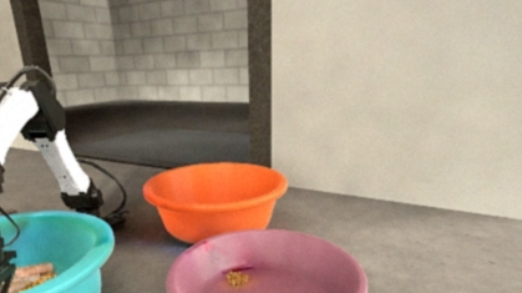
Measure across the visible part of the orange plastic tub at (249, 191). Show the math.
True size ~ 35.1 cm
Opposite edges: (159, 211), (287, 183)
Size in the image = sqrt((287 - 159)**2 + (211 - 183)**2) = 131 px
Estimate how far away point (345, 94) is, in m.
1.213
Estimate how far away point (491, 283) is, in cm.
77.9
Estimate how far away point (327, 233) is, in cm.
102.8
